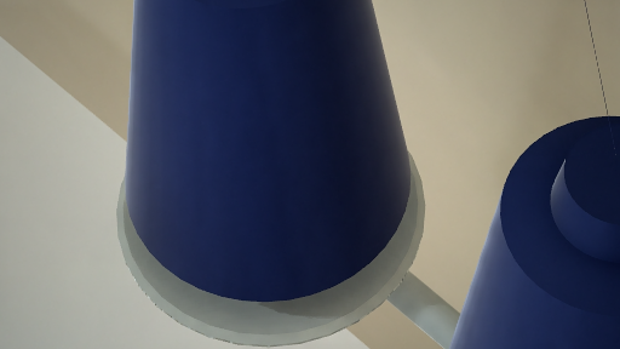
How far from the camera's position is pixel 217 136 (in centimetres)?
50.9

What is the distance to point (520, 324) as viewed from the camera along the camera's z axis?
0.448 metres

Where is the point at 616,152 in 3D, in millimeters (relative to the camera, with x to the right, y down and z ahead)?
(61, -4, 433)

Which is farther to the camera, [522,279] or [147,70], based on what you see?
[147,70]

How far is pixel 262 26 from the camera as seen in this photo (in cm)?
47.9

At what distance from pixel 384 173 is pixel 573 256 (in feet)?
0.386

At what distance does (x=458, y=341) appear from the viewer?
0.490 meters

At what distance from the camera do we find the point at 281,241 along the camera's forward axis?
0.538 meters

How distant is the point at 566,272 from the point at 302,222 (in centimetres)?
11.3

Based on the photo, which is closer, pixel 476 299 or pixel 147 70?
pixel 476 299

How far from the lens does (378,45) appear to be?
1.715 feet

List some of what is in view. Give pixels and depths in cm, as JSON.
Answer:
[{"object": "navy thread cone", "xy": [247, 186], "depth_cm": 52.1}]

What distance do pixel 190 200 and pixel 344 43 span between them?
6.2cm

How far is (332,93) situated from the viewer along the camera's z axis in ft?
1.659

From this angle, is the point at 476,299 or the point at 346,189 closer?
the point at 476,299

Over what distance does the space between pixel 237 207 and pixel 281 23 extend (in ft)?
0.210

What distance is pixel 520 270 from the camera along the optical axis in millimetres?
438

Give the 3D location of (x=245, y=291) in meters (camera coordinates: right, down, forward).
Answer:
(-0.016, 0.030, 0.553)
